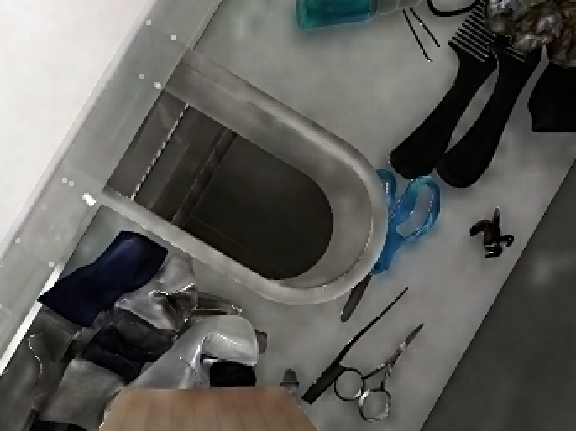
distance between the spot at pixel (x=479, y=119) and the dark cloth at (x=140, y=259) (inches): 11.7
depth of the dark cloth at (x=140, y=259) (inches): 12.9
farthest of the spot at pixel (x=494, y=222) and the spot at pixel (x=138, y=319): spot at pixel (x=494, y=222)
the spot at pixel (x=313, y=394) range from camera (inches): 15.6
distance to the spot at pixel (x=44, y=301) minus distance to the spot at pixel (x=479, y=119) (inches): -4.4
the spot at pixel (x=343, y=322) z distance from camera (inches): 16.3
